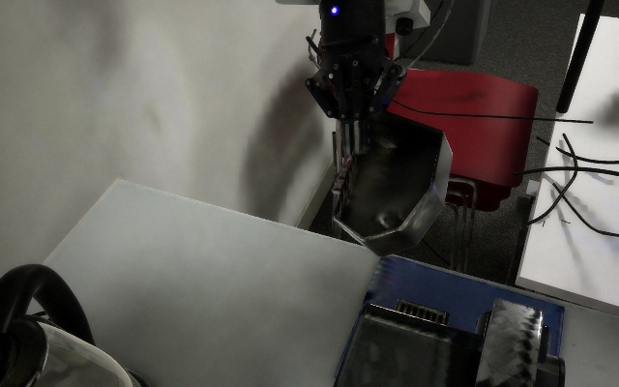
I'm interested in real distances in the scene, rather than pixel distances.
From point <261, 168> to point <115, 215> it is 0.65 metres.
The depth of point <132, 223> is 0.85 metres.
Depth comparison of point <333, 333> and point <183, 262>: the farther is point <183, 262>.
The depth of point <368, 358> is 0.40 metres.
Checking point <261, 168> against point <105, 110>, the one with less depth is point <105, 110>.
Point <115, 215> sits 0.87 metres from the camera.
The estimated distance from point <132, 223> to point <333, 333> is 0.42 metres.
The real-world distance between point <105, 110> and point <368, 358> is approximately 0.69 metres.
